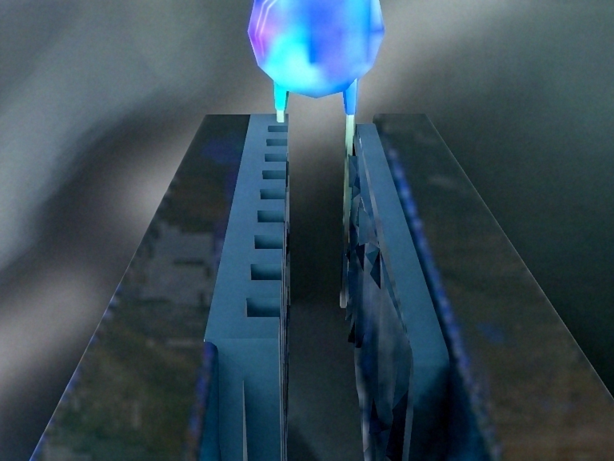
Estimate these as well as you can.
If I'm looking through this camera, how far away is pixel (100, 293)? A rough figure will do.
17 cm
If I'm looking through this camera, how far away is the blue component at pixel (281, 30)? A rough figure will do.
6 cm
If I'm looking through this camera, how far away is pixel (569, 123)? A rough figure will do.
13 cm
